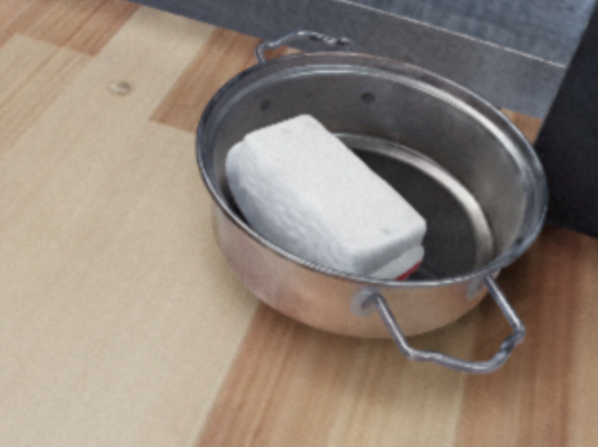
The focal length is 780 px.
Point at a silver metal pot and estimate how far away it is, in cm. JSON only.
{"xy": [467, 247], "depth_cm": 24.3}
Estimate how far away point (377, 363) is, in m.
0.210
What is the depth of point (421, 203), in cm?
25.3
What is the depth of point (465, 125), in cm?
25.1
